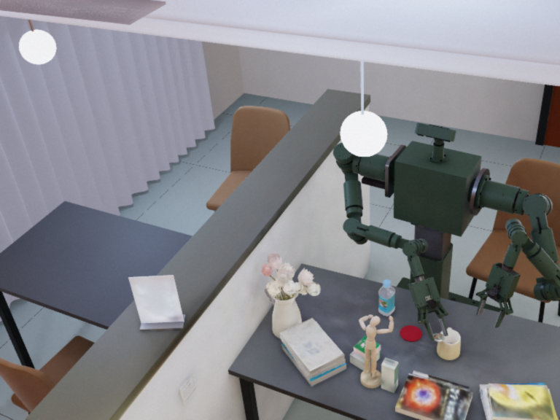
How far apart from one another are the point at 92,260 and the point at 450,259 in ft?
5.535

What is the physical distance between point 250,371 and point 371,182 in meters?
0.935

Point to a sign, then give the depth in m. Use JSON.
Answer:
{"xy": [158, 307], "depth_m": 2.314}

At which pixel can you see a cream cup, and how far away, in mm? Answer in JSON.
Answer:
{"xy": [452, 349], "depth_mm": 2645}

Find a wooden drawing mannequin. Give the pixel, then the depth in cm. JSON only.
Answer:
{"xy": [368, 380], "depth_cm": 261.0}

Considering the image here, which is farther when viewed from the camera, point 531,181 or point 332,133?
point 531,181

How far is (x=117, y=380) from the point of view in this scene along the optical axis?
2.168 m

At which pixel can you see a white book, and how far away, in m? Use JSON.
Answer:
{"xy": [304, 338], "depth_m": 2.722}

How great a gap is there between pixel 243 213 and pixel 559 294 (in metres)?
1.242

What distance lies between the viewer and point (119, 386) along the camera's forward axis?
7.056ft

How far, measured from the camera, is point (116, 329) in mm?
2352

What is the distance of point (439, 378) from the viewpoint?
258.4 centimetres

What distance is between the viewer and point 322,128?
3.352 m

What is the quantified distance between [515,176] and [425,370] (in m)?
1.359

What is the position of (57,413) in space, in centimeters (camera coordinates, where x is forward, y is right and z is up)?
(208.6, -66.9, -61.2)

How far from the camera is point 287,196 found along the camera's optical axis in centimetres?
291.0

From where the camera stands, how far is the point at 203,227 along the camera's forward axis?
278.2 cm

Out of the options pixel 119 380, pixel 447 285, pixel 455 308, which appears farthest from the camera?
pixel 447 285

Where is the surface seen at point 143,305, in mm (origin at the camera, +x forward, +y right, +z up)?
(2310, -456, -317)

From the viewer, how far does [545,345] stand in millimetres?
2706

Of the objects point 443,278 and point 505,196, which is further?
point 443,278
